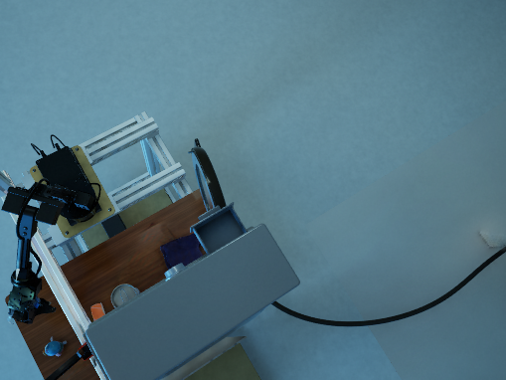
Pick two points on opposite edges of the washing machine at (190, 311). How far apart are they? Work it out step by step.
Actual size ≈ 38.7 cm
Edges: (99, 367), (284, 255)
Apparent size = √((284 - 99)² + (367 - 255)²) = 216 px
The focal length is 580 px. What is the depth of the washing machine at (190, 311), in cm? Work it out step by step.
Distance from the camera = focal length × actual size / apparent size = 580 × 38.7 / 216 = 103.9 cm
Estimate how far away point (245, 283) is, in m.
1.12
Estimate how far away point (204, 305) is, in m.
1.09
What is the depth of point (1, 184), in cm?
145.1
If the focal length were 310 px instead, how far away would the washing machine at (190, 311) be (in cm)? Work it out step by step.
Distance from the camera = focal length × actual size / apparent size = 310 × 38.7 / 216 = 55.5 cm
